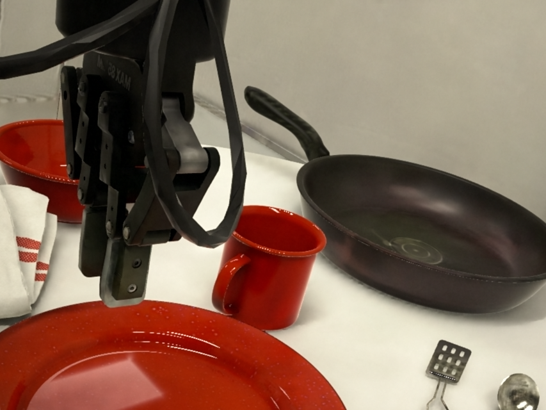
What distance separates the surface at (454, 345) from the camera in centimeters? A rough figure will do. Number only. 72
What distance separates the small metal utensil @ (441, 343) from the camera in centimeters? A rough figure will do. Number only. 72
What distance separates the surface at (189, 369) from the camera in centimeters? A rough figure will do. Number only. 57
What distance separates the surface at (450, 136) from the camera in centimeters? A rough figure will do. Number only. 132
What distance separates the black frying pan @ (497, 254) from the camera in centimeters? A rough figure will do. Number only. 94
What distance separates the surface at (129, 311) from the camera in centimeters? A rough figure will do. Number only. 60
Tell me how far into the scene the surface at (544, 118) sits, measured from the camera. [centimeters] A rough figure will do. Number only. 119
